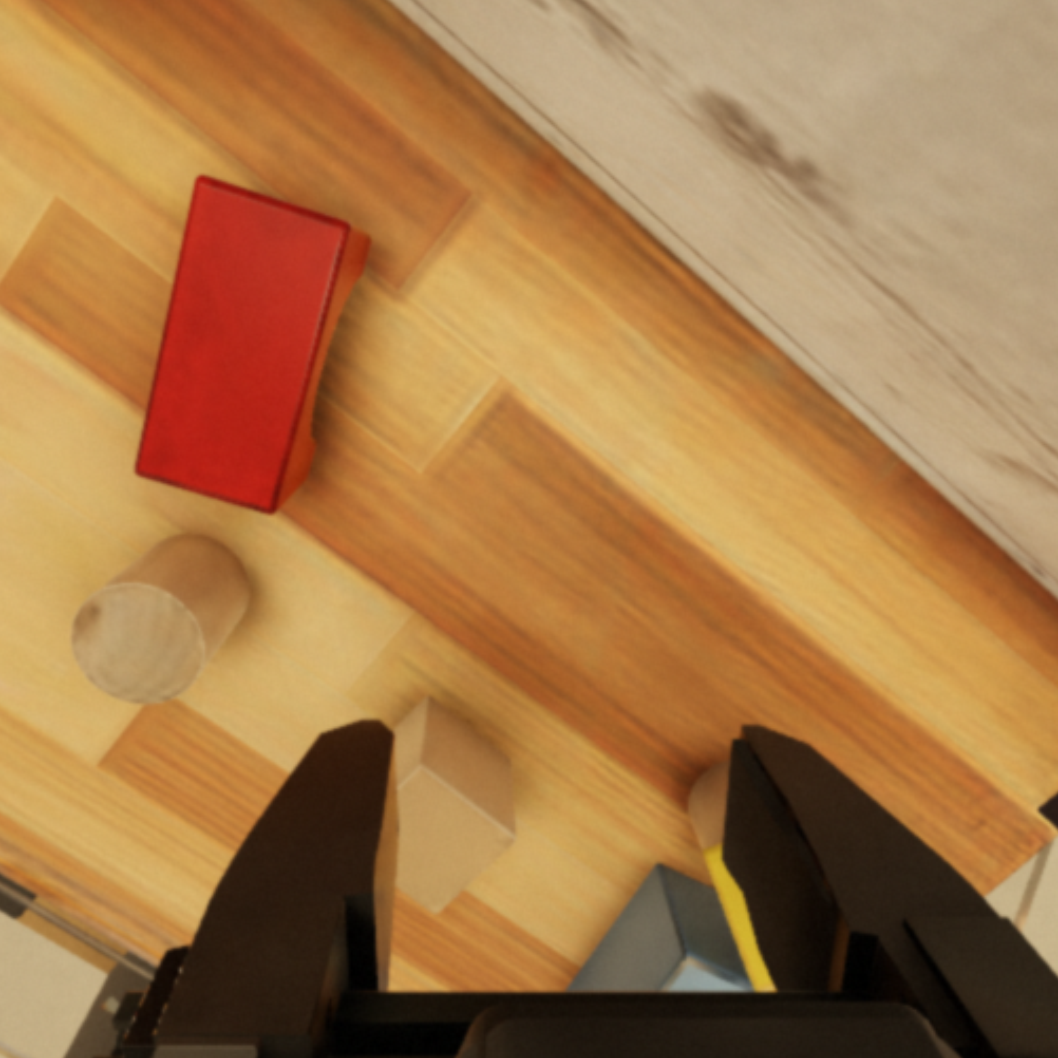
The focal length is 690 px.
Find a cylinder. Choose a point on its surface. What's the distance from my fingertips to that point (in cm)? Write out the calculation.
Where the fingertips would meet: at (560, 783), depth ≈ 11.0 cm
Cylinder: at (182, 598), depth ≈ 14.5 cm
Forward = object depth - fingertip depth = 14.5 - 11.0 = 3.5 cm
Right of the fingertips ≈ -7.6 cm
Down from the fingertips ≈ -2.2 cm
Distance = √(forward² + right² + down²) = √(3.5² + (-7.6)² + (-2.2)²) = 8.7 cm
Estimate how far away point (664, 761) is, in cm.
18.7
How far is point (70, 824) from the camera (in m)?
0.192
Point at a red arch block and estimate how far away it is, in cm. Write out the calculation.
Pixel: (267, 315)
Edge pixels: (205, 495), (286, 200)
Size in the image = √((286 - 205)² + (495 - 200)²) = 306 px
True size ≈ 6.0 cm
Depth = focal length × true size / size in the image = 690 × 6.0 / 306 = 13.5 cm
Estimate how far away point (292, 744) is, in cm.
18.6
